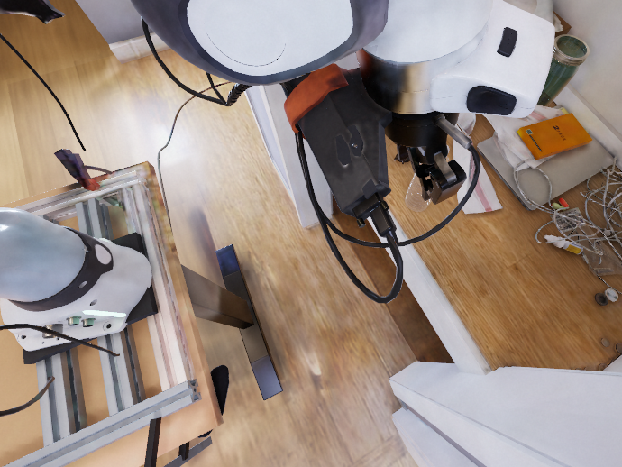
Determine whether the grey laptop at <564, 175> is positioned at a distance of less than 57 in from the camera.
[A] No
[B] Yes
B

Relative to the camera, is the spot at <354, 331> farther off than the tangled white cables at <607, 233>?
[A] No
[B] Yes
B

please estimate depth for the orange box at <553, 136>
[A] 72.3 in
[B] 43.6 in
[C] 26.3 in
C

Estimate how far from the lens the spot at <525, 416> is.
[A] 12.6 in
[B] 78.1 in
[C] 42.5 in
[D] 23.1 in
A

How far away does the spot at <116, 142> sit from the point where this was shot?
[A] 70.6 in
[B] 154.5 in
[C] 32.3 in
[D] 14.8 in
A

